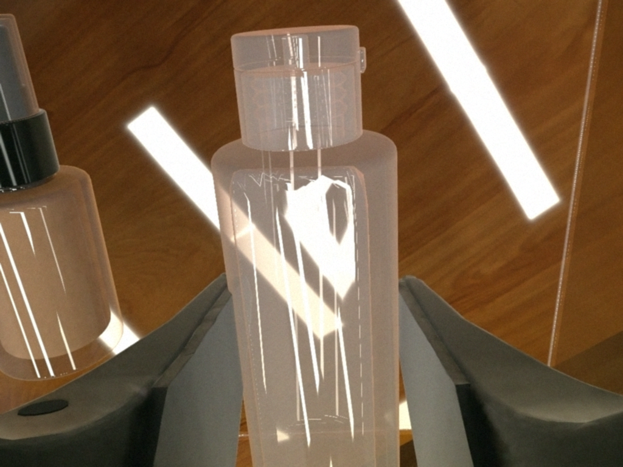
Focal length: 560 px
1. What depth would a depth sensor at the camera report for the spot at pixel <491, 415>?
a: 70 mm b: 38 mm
a: 70 mm
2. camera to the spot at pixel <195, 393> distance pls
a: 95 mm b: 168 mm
a: 95 mm
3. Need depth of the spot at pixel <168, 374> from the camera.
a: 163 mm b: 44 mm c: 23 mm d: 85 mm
d: 85 mm
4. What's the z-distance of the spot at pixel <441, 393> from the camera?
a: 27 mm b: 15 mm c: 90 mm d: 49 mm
c: 90 mm
